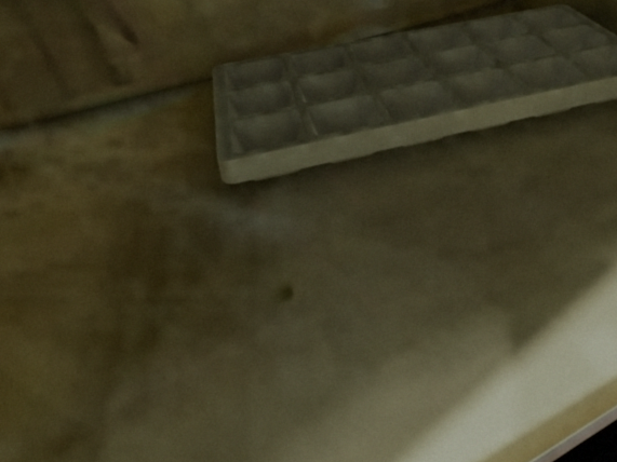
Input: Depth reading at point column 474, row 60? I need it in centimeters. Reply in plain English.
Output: The camera sees point column 474, row 60 at a depth of 32 centimetres.
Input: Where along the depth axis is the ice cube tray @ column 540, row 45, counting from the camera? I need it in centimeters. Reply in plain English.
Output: Measured from the camera, the ice cube tray @ column 540, row 45 is 32 centimetres away.
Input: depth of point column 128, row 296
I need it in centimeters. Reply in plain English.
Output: The distance between the camera and point column 128, row 296 comes out to 25 centimetres.
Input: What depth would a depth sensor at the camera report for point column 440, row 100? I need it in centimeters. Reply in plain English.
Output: Point column 440, row 100 is at a depth of 29 centimetres.
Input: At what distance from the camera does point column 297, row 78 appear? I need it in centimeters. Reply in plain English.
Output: The image puts point column 297, row 78 at a depth of 32 centimetres.
